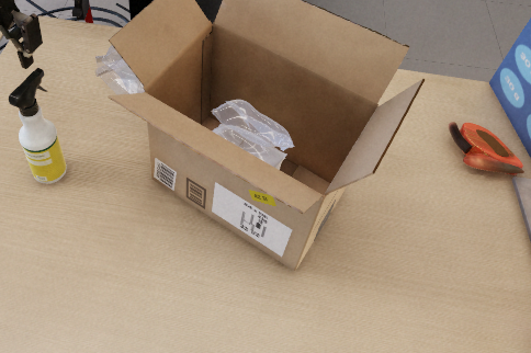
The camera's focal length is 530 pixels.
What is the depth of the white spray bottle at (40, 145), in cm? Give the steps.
Actual size ≈ 6.4 cm
Opposite edges: (24, 150), (59, 140)
Apparent size = sqrt((59 - 24)^2 + (150 - 140)^2) = 36 px
Depth = focal length * actual size / apparent size = 530 * 6.4 / 36 = 94.2 cm
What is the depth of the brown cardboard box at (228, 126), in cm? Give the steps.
Actual size ≈ 42.6 cm
Opposite edges: (182, 199), (308, 2)
Apparent size = sqrt((308 - 182)^2 + (199 - 2)^2) = 234 px
Depth = focal length * actual size / apparent size = 530 * 42.6 / 234 = 96.5 cm
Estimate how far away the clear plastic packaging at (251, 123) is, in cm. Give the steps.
Actual size ≈ 15.4 cm
Opposite edges: (221, 104), (287, 147)
Apparent size = sqrt((287 - 221)^2 + (147 - 104)^2) = 79 px
Depth = focal length * actual size / apparent size = 530 * 15.4 / 79 = 103.3 cm
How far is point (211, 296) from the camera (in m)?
0.917
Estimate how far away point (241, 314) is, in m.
0.899
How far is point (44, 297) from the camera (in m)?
0.911
